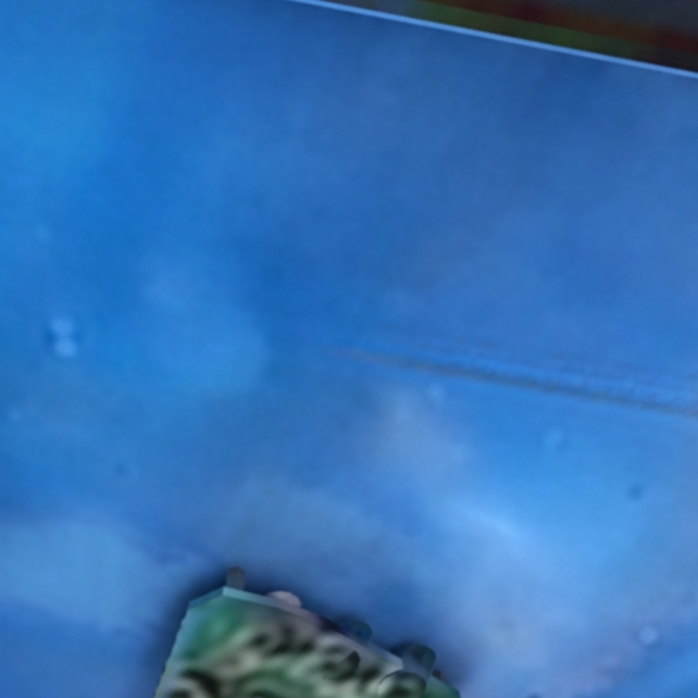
range to the point at (223, 598): 4.2 inches.
sensor-to-small green circuit board at (264, 688) distance: 4.6 inches.
camera depth of the point at (248, 606): 4.3 inches.
the point at (265, 673) z-depth: 4.5 inches.
Euclidean distance the small green circuit board at (264, 688) to the point at (248, 606): 0.7 inches.
distance from camera to the point at (251, 664): 4.5 inches.
the point at (289, 602) camera depth: 4.5 inches.
3D distance between the point at (223, 598) and the point at (179, 674): 0.6 inches.
